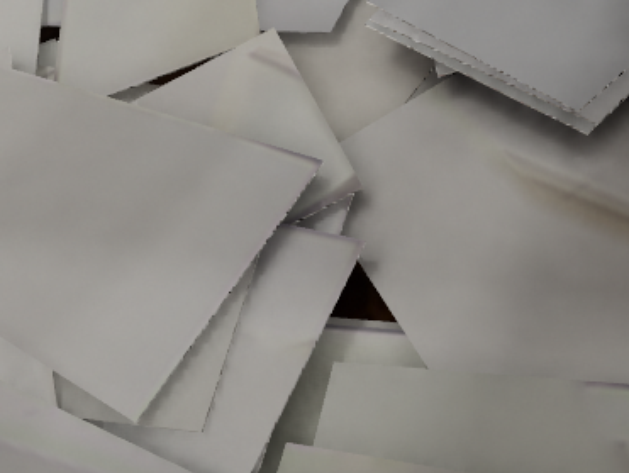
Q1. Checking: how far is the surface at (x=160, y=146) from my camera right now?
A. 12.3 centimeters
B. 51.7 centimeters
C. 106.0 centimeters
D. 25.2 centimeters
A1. D. 25.2 centimeters

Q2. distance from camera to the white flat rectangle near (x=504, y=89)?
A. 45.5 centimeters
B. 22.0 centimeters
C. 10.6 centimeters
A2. B. 22.0 centimeters

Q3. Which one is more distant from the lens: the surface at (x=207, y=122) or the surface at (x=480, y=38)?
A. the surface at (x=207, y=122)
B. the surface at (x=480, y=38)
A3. A. the surface at (x=207, y=122)

